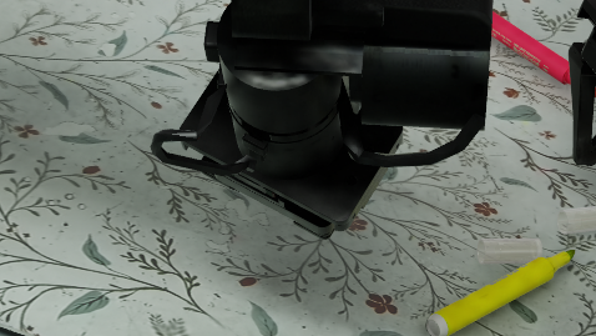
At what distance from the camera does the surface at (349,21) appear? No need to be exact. Depth: 82 cm.
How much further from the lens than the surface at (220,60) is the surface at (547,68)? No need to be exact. Approximately 41 cm.
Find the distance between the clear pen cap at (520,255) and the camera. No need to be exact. Roughly 108 cm.
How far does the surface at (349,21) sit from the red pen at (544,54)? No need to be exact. About 47 cm, straight-line.
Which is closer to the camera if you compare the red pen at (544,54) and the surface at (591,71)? The surface at (591,71) is nearer.
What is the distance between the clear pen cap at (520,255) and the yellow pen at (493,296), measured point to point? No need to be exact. It's about 5 cm.
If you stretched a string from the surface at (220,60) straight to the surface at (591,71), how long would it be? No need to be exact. I'd say 31 cm.
